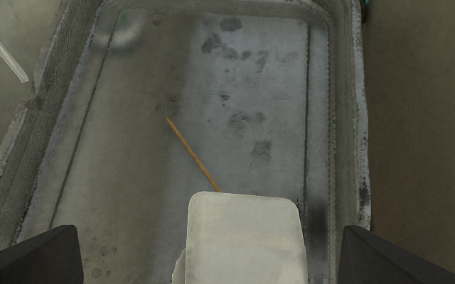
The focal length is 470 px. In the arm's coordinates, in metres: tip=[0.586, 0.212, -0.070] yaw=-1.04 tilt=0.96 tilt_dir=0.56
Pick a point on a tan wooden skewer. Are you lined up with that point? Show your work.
Tan wooden skewer: at (182, 138)
Where the gripper would land if lowered vertically: (216, 280)
Error right in the picture ≈ -0.040 m
Error up in the picture ≈ 0.160 m
Picture right, in the arm's axes = (cos(yaw), sin(yaw)) = (cos(-1.04), sin(-1.04)) = (0.506, -0.862)
Picture up, in the arm's axes = (-sin(yaw), cos(yaw)) = (0.862, 0.506)
Move = error right × picture right + error up × picture up = -0.040 × (0.506, -0.862) + 0.160 × (0.862, 0.506) = (0.118, 0.115) m
Goal = tip + move = (0.586, 0.212) + (0.118, 0.115) = (0.704, 0.327) m
Distance to move = √(0.118² + 0.115²) = 0.165 m
Lined up (within 0.02 m)? 0.165 ≥ 0.02, so no
